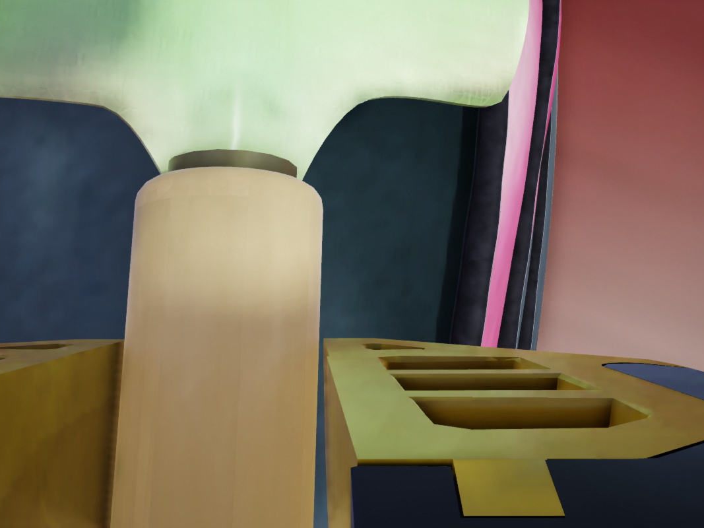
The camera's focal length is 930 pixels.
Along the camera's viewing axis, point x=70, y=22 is 0.092 meters out.
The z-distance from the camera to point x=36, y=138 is 0.152 meters.
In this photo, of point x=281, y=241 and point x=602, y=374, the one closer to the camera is point x=602, y=374.
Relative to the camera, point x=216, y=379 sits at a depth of 0.083 meters.
